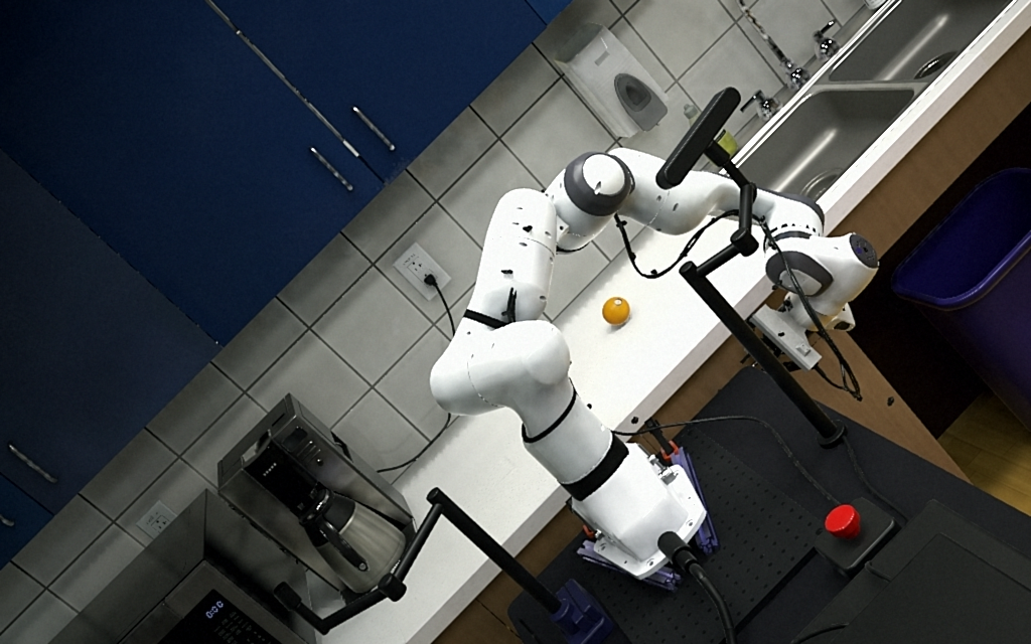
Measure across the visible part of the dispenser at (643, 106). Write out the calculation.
True size ≈ 14.7 cm
Edges: (616, 75), (659, 124)
Size in pixels = √((659 - 616)² + (124 - 75)²) = 65 px
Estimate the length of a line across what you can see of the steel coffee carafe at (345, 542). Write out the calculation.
True size ≈ 13.6 cm
Edges: (326, 562), (375, 513)
Size in pixels = √((375 - 326)² + (562 - 513)²) = 69 px
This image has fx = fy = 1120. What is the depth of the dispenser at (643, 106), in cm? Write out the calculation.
Depth = focal length × true size / size in pixels = 1120 × 14.7 / 65 = 253.3 cm
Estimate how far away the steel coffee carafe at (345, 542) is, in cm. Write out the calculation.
Depth = focal length × true size / size in pixels = 1120 × 13.6 / 69 = 220.8 cm
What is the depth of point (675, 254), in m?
2.455
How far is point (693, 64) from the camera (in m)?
2.648
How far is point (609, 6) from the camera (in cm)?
256.5
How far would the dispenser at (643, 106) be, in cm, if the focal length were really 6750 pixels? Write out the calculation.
Depth = focal length × true size / size in pixels = 6750 × 14.7 / 65 = 1526.5 cm
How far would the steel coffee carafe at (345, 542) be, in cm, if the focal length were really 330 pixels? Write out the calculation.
Depth = focal length × true size / size in pixels = 330 × 13.6 / 69 = 65.0 cm
